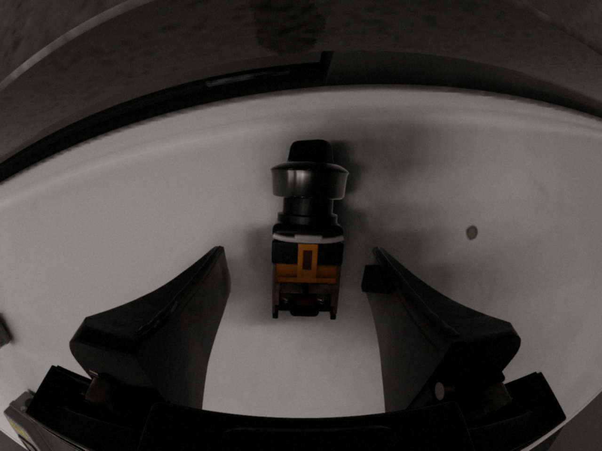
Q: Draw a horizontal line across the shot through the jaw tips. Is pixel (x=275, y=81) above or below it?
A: In the shot, pixel (x=275, y=81) is above the jaw tips.
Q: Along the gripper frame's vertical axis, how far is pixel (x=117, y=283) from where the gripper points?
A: 2.6 cm down relative to the gripper axis.
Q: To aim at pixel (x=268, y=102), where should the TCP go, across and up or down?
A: It needs 1.5 cm left and 6.6 cm up.
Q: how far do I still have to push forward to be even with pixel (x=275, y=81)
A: 6.0 cm or so.
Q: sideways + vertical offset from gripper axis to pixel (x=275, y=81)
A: You'd move 1.3 cm left and 7.7 cm up.
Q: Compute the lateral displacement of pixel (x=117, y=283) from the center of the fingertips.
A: 11.3 cm left to line up with pixel (x=117, y=283).
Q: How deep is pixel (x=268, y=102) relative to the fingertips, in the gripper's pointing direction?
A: 4.2 cm in the pointing direction.
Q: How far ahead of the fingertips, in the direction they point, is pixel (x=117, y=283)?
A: Looks like 0.9 cm.
